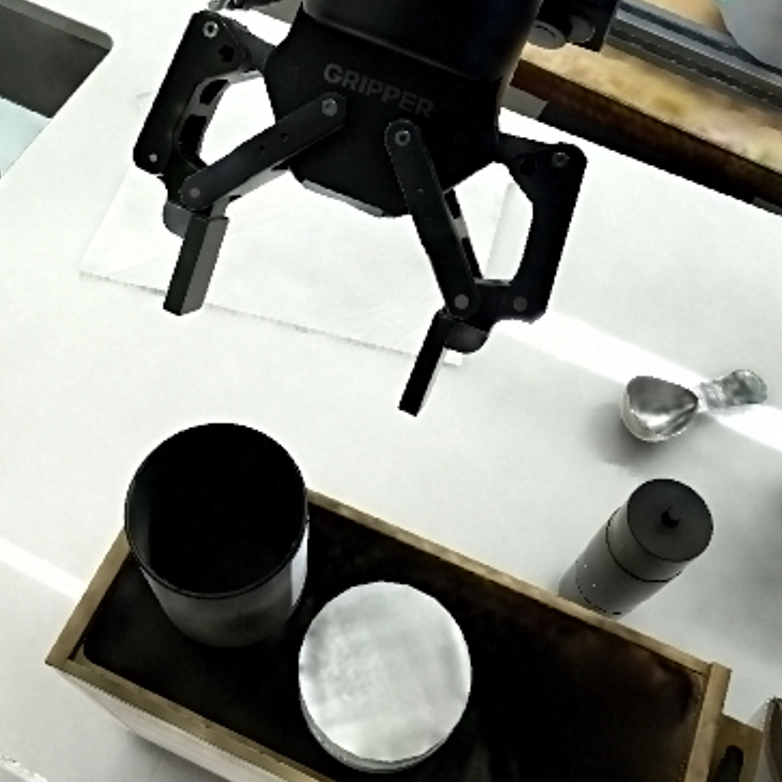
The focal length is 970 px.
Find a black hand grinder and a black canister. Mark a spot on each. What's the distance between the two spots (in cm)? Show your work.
Black hand grinder: at (602, 572), depth ~ 52.2 cm
Black canister: at (185, 501), depth ~ 39.9 cm
Offset across the image ~ 21.1 cm
Depth offset = 52.2 - 39.9 = 12.3 cm
Distance = sqrt(offset across the image**2 + depth offset**2) = sqrt(21.1**2 + 12.3**2) = 24.4 cm
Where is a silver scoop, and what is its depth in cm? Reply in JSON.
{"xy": [660, 400], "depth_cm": 67.2}
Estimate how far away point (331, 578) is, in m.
0.41
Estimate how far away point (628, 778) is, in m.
0.38
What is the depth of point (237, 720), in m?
0.38
